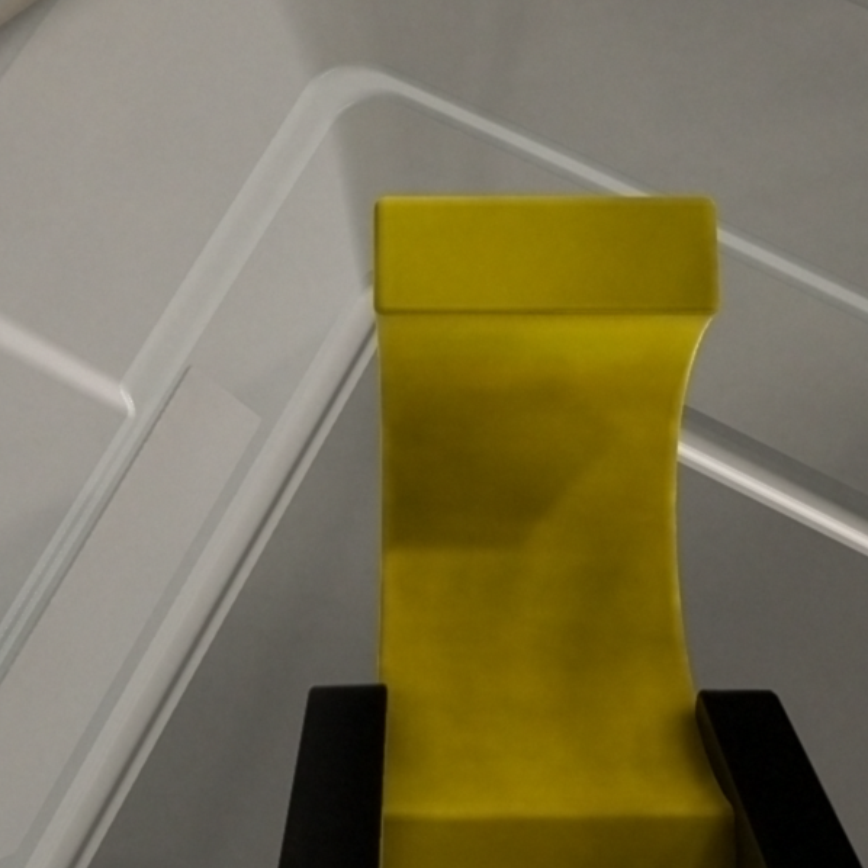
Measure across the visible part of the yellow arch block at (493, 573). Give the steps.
True span ≈ 3.0 cm
Edges: (380, 575), (677, 570)
Span in the image = √((677 − 380)² + (575 − 570)²) = 297 px
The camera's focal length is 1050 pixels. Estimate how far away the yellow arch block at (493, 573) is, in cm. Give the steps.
Depth = focal length × true span ÷ span in the image = 1050 × 3.0 ÷ 297 = 10.6 cm
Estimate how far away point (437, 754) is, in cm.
9.1
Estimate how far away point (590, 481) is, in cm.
10.5
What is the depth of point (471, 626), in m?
0.102
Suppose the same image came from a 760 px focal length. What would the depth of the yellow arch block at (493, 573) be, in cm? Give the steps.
Depth = focal length × true span ÷ span in the image = 760 × 3.0 ÷ 297 = 7.7 cm
